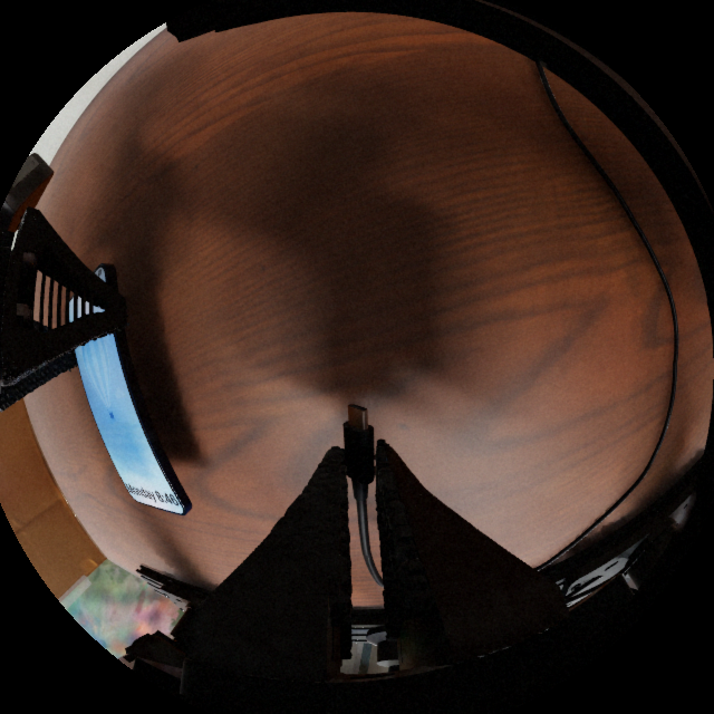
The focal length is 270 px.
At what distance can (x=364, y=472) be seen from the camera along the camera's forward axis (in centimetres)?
8.7

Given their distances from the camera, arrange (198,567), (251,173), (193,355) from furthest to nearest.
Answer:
(198,567) → (193,355) → (251,173)

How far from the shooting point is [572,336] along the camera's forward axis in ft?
0.34

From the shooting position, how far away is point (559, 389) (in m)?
0.11

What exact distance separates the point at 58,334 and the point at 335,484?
0.388 feet

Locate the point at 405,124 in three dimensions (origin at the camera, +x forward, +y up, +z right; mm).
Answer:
(96, 117, 24)

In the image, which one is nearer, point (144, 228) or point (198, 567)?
point (144, 228)

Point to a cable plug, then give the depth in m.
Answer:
(362, 435), 0.084 m

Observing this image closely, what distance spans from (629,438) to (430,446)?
0.15 m

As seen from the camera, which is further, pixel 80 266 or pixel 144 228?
pixel 144 228

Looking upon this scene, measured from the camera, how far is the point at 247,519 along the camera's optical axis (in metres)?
0.16

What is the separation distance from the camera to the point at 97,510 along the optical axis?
241 mm

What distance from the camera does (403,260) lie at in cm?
11.1

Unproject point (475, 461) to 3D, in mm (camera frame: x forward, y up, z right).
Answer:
(124, -55, 63)

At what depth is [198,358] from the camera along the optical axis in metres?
0.14

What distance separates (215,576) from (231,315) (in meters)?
0.29

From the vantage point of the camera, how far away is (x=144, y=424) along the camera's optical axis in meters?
0.11

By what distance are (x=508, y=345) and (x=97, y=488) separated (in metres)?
0.49
